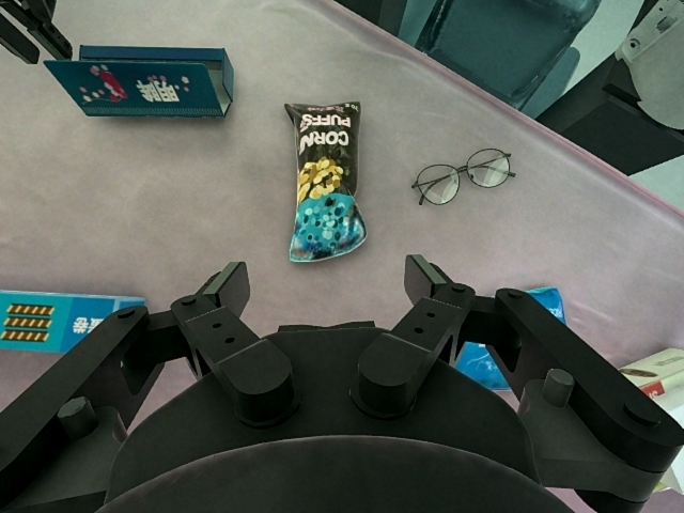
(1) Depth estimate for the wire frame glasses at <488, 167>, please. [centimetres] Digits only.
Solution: 34.0
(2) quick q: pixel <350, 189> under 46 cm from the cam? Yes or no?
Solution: yes
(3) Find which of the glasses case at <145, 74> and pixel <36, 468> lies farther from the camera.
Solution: glasses case at <145, 74>
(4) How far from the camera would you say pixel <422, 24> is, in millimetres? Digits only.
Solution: 792
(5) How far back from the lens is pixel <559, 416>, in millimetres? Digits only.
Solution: 62
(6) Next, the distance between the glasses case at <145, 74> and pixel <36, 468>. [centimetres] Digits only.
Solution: 35.1
